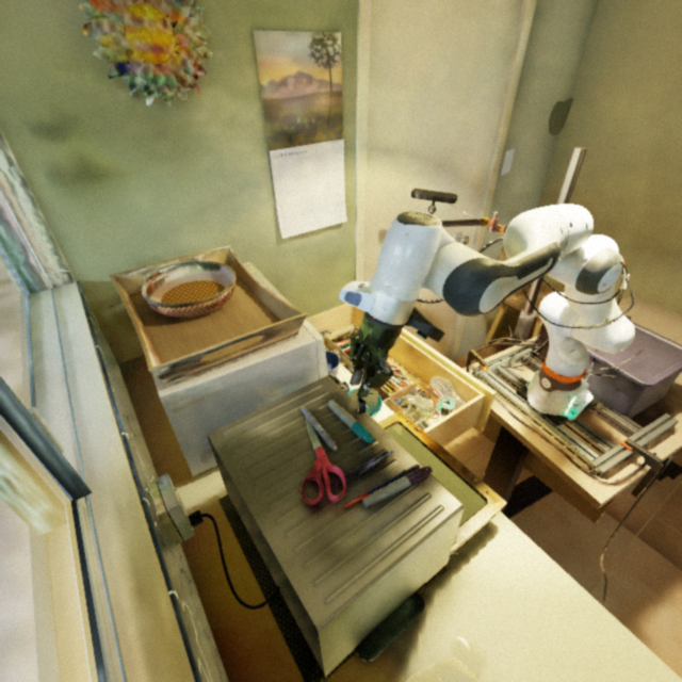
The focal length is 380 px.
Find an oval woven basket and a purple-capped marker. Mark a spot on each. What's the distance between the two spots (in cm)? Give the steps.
Oval woven basket: pixel (184, 282), depth ≈ 114.7 cm
Purple-capped marker: pixel (388, 490), depth ≈ 64.9 cm
Difference across the image ≈ 69.9 cm
Depth difference = 114.7 - 64.9 = 49.8 cm
Straight-line distance = √(difference across the image² + depth difference²) = √(69.9² + 49.8²) = 85.8 cm
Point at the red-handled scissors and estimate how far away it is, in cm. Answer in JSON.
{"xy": [319, 464], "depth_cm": 69.6}
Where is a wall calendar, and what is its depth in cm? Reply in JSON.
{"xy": [297, 129], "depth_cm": 128.5}
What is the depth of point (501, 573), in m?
0.79
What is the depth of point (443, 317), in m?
2.44
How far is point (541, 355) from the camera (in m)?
1.51
